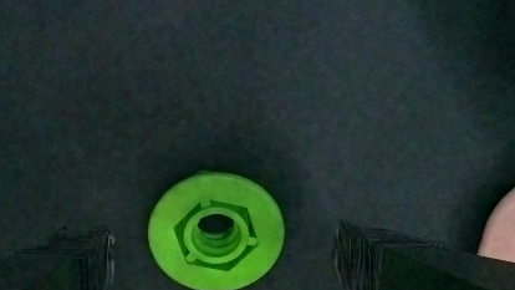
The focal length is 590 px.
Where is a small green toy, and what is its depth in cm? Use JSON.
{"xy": [234, 261], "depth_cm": 15.5}
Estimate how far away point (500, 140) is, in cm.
15.3
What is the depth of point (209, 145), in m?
0.15
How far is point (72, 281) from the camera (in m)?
0.11
